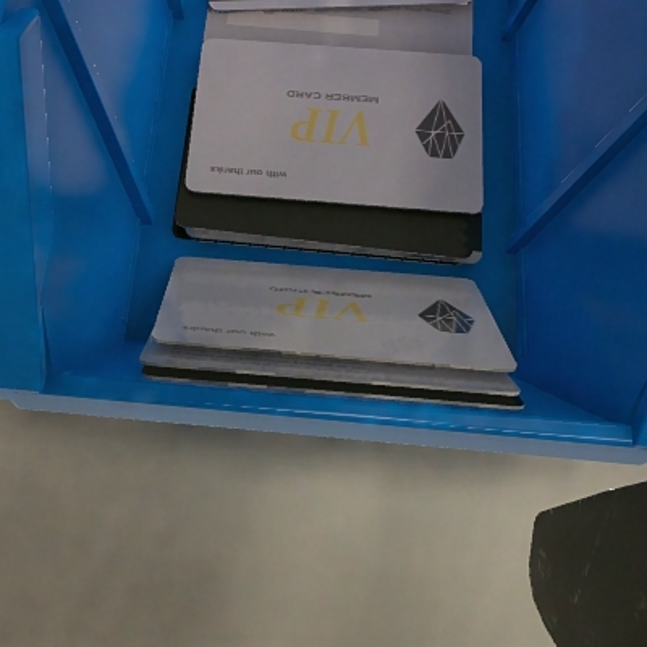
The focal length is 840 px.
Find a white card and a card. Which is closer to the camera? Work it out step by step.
White card: at (202, 296), depth ≈ 22.0 cm
Card: at (319, 154), depth ≈ 24.6 cm
Compare the depths: 22.0 < 24.6
Closer to the camera: white card
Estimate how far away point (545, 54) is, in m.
0.239
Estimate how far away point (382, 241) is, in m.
0.239
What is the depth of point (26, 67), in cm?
14.7
